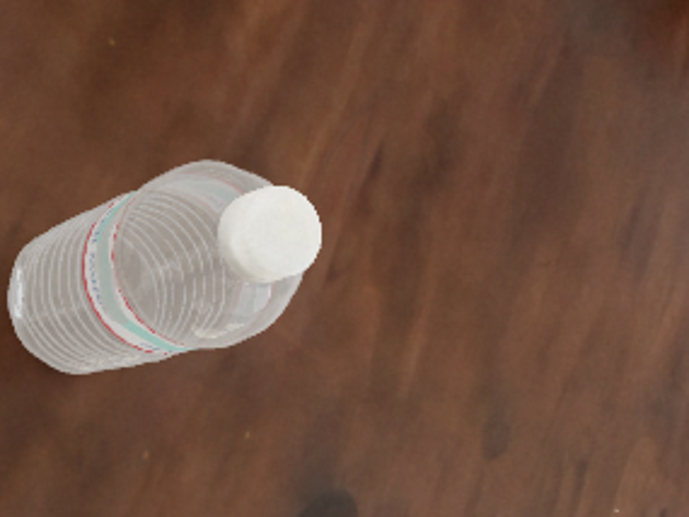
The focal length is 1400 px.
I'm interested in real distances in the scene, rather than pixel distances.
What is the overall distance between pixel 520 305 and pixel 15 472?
0.911 ft

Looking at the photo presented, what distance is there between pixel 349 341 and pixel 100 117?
158 millimetres

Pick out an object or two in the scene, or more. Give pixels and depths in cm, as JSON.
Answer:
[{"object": "clear water bottle", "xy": [146, 250], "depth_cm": 46.8}]

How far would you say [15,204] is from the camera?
60.6 centimetres

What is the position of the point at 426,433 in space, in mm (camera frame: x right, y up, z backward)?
(41, -87, -692)

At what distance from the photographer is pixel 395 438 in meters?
0.682

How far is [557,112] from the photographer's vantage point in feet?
2.505

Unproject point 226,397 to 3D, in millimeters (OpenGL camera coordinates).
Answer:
(-54, -63, -641)

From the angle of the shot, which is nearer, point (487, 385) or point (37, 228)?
point (37, 228)

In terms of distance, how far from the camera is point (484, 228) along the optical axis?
72.8cm

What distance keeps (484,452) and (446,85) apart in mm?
191

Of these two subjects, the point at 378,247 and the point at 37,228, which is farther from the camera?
the point at 378,247

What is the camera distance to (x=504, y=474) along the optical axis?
2.334ft

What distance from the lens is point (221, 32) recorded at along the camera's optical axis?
66.7 centimetres

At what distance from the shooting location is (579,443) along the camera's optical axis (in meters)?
0.739

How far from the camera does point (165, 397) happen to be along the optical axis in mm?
627

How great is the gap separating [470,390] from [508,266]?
70 millimetres

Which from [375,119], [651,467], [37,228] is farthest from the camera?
[651,467]
